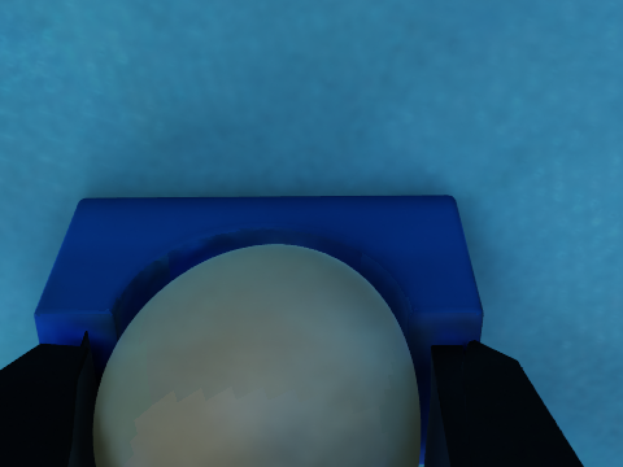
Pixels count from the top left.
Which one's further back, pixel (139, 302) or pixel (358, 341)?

My answer is pixel (139, 302).

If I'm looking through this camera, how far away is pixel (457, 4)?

Somewhere near 5.2 inches.

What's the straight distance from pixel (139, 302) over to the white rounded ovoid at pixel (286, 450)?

Roughly 1.6 inches.

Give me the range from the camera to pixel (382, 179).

Its depth is about 5.8 inches.

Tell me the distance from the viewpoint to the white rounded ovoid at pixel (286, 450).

It's roughly 4.1 inches from the lens.

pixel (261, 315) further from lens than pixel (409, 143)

no

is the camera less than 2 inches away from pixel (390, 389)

no

